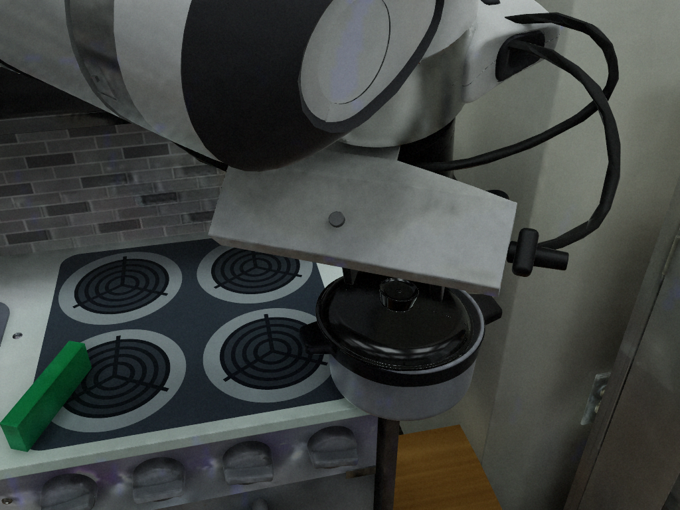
Q1. Can you measure point (x=354, y=132) to the stove knob located at (x=243, y=456) in millimetres?
A1. 323

Q2. Estimate the camera's range to point (x=561, y=216). Answer in millimetres.
A2. 825

Q3. distance point (x=289, y=325) and the green block located at (x=52, y=385)
Answer in millimetres.
A3. 204

Q4. Which has the larger depth value, point (x=289, y=325) or point (x=81, y=125)?
A4. point (x=289, y=325)

Q5. Any idea how far point (x=81, y=125) is from point (x=561, y=216) in millimetres?
A5. 585

